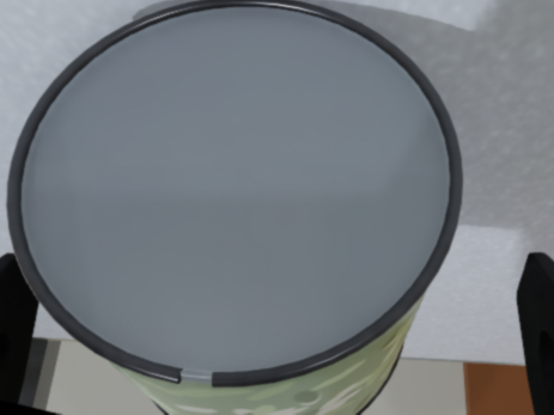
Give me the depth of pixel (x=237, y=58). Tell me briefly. 0.122 m, roughly.
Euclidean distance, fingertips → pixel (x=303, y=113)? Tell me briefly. 0.037 m, roughly.
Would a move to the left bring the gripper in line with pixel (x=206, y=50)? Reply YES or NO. YES
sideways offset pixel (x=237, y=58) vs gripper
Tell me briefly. It comes to 0.006 m left.
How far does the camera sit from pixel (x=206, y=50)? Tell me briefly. 0.123 m or so.
